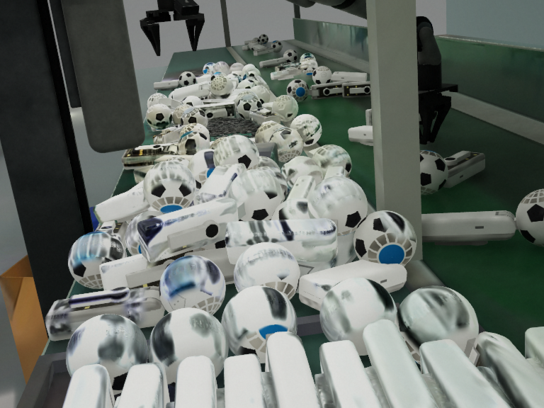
The distance from the camera to pixel <25, 151> is 102.1 cm.
Of the soccer ball headed toy at <265, 197> and pixel <334, 132>, the more distant from the viewpoint is pixel <334, 132>.
The estimated depth of pixel <216, 112> from the camera is 162.4 cm.
From where the picture was taken, pixel <465, 117> is about 136.1 cm away.
The depth of pixel <110, 390> is 45.2 cm.
Of pixel <421, 324> and pixel <44, 88>, the one sitting further away is pixel <44, 88>.
A straight line from pixel <334, 132> to the soccer ball headed toy at <265, 197> would be 68.5 cm long.
